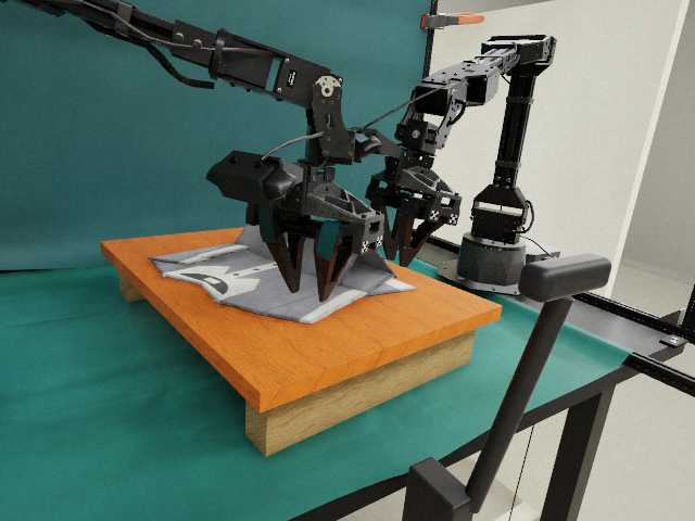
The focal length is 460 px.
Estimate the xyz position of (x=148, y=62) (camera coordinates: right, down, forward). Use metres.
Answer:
(-0.373, -0.371, 0.860)

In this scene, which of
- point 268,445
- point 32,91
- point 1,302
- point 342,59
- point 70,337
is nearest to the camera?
point 268,445

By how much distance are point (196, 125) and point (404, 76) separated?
0.560 m

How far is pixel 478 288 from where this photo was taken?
85.7cm

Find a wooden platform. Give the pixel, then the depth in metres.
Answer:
(335, 365), 0.433 metres

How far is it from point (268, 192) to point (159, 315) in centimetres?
42.4

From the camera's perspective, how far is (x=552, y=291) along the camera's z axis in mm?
313

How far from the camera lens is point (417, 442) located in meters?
0.473

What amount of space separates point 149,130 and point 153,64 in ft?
0.401

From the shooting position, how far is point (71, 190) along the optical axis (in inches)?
33.43

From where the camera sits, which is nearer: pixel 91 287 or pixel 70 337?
pixel 70 337

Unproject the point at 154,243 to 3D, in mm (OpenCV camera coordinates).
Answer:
(-319, -28, 759)

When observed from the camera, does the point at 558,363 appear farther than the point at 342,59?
No

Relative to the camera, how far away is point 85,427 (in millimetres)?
456

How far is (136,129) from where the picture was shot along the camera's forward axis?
881mm

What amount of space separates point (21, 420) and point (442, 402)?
447mm

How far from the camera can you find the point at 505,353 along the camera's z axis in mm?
677

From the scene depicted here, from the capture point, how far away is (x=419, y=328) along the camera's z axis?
1.726 ft
